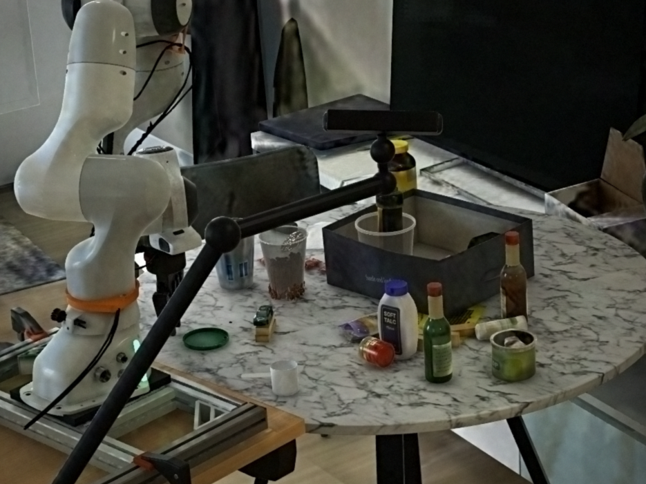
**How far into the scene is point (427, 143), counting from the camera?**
4.88 metres

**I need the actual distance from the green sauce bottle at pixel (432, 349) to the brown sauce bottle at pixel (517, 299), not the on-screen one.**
0.27 metres

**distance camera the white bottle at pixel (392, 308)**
3.33 metres

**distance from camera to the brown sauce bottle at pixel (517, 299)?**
3.43 metres

